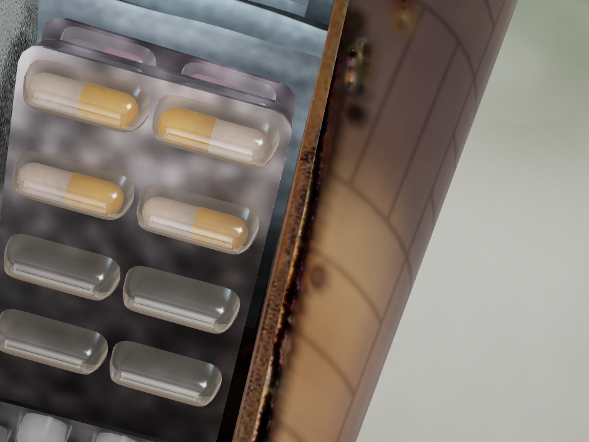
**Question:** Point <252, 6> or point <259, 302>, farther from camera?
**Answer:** Point <259, 302>.

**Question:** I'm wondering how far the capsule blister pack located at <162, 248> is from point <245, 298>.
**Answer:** 0.8 inches.

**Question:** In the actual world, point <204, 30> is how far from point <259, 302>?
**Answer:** 3.1 inches.

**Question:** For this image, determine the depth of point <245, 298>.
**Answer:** 10.1 inches.

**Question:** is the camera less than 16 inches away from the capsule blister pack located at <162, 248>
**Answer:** Yes.

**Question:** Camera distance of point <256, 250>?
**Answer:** 9.9 inches.

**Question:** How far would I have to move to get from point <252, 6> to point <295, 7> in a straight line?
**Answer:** 0.4 inches.

